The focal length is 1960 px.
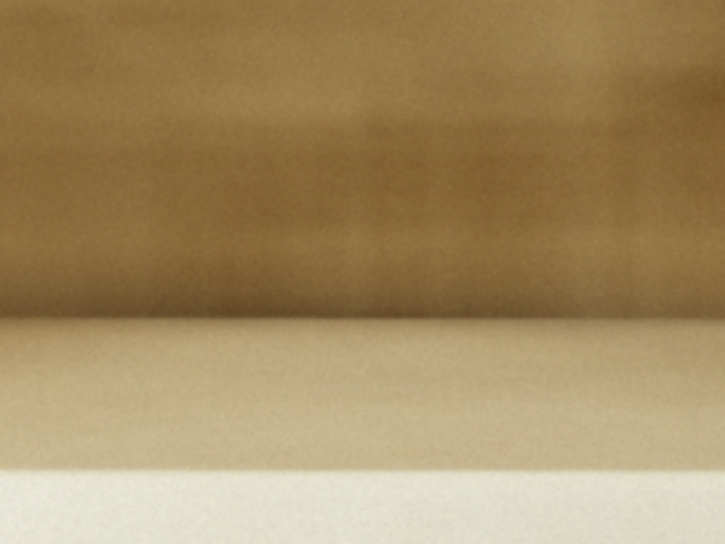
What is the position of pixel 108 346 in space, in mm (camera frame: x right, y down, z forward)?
(-21, 6, 158)

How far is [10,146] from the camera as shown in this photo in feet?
0.59

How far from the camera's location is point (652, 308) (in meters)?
0.18

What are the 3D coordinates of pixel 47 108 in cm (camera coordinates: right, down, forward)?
(-2.9, -1.5, 18.0)

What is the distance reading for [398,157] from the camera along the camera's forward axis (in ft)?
0.59

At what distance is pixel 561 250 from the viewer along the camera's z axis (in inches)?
7.12

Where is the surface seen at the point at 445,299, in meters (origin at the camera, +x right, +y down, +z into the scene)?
(0.008, 0.003, 0.181)

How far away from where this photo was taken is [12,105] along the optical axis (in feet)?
0.59

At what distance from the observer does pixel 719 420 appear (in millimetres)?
119

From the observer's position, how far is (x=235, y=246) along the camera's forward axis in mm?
181

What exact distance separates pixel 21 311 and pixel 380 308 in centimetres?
3.3

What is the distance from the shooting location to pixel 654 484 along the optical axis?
0.331 ft

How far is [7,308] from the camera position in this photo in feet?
0.59
